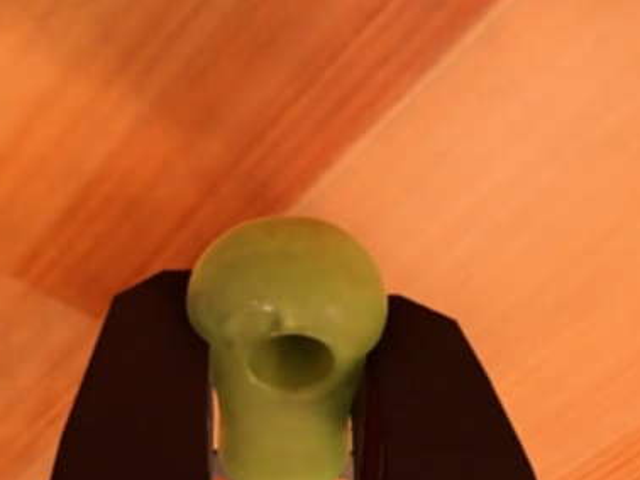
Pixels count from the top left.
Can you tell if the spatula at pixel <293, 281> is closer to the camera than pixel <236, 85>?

Yes.

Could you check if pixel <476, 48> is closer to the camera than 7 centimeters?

No.

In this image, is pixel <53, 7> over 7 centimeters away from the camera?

Yes.

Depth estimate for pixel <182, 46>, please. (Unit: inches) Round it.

About 6 inches.

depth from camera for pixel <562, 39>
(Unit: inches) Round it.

About 6 inches.

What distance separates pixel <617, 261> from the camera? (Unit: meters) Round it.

About 0.19 meters.

